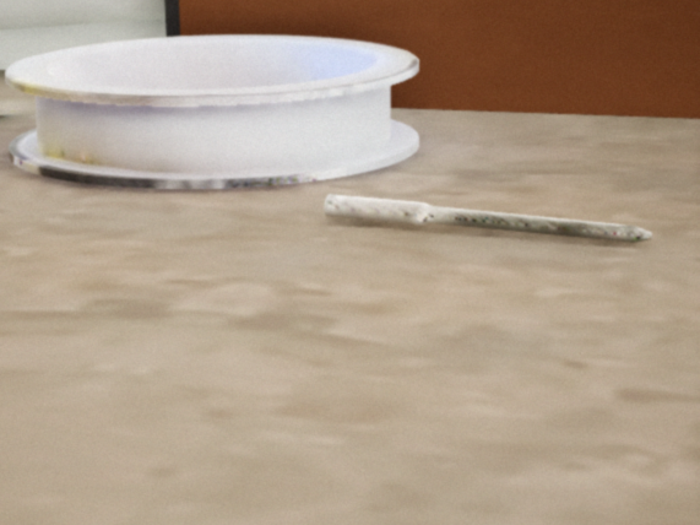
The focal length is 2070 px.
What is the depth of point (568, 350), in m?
0.26
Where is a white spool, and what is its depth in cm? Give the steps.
Position in the image: (242, 130)
Endpoints: (35, 111), (389, 111)
Span in the image = 389 − 35 = 354 px
Actual span ≈ 6.5 cm
Distance = focal length × actual span / span in the image = 2070 × 6.5 / 354 = 38.0 cm
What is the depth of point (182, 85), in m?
0.42
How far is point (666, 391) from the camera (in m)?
0.24
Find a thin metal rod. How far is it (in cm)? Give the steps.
Position in the image: (408, 215)
Endpoints: (325, 205), (651, 235)
Span in the image = √((651 − 325)² + (235 − 205)²) = 327 px
Actual span ≈ 5.3 cm
Distance = focal length × actual span / span in the image = 2070 × 5.3 / 327 = 33.6 cm
